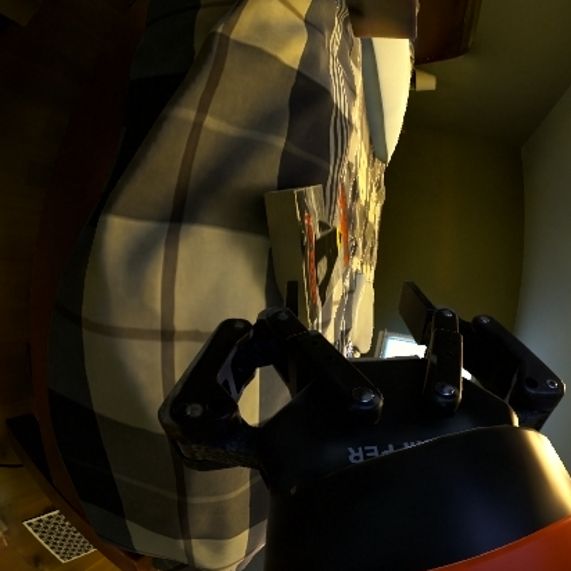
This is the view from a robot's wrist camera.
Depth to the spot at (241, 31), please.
approximately 159 mm
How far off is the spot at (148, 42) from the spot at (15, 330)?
approximately 653 mm
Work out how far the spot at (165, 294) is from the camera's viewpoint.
approximately 170 mm
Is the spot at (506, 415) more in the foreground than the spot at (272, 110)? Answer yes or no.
yes
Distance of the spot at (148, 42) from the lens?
approximately 171 mm
